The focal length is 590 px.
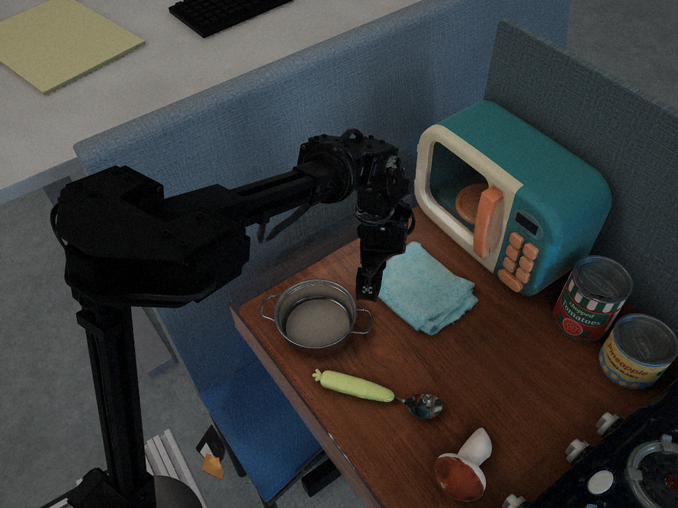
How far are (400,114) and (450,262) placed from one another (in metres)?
0.23

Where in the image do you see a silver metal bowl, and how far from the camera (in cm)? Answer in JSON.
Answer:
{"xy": [330, 317], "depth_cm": 73.7}

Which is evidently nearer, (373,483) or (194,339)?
(373,483)

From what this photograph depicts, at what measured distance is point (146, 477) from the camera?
0.43 metres

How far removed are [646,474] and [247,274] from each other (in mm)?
532

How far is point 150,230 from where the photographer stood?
0.991ft

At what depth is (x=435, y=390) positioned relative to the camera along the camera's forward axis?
2.204 feet

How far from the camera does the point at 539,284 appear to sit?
27.66 inches

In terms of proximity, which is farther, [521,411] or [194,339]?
[194,339]

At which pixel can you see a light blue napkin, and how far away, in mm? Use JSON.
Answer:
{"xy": [447, 296], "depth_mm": 742}

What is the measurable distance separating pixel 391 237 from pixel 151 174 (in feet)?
0.94

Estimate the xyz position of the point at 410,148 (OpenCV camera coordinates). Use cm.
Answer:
(10.9, -16.1, 89.9)

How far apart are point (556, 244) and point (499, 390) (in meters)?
0.18

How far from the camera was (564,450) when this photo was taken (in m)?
0.62

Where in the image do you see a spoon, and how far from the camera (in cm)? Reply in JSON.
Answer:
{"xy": [425, 405], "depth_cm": 65.6}

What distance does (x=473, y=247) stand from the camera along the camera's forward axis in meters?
0.76

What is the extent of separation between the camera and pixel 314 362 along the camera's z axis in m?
0.70

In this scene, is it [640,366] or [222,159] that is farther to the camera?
[222,159]

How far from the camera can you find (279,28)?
1124 millimetres

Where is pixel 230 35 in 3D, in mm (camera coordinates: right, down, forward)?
(-205, -412, 1113)
